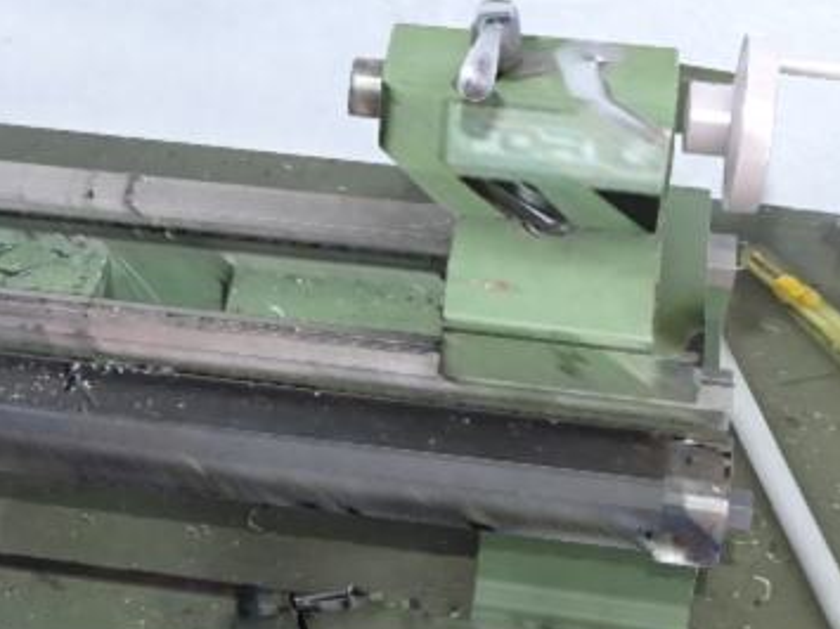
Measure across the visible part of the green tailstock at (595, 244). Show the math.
Real span ≈ 15.9 cm
Edge pixels: (576, 389), (624, 42)
Apparent span = √((624 - 576)² + (389 - 42)²) = 350 px
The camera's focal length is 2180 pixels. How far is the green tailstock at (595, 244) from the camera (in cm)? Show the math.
Depth = focal length · real span / apparent span = 2180 · 15.9 / 350 = 99.0 cm
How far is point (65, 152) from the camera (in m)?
1.424
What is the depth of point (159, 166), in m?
1.409
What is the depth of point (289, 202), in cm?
111.0
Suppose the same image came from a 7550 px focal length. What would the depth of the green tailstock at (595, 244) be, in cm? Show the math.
Depth = focal length · real span / apparent span = 7550 · 15.9 / 350 = 343.0 cm
